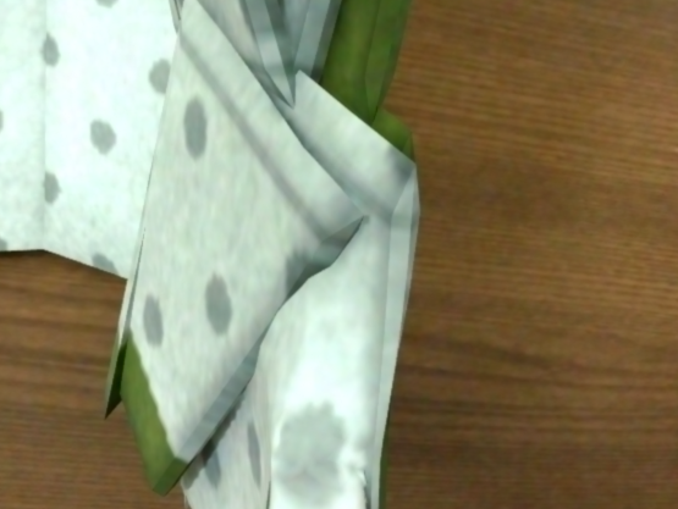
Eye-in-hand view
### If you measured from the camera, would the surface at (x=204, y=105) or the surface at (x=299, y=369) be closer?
surface at (x=299, y=369)

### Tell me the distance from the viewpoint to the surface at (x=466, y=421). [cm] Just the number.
38.0

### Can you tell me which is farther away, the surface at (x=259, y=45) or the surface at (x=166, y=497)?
surface at (x=166, y=497)

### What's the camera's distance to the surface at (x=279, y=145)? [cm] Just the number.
14.0

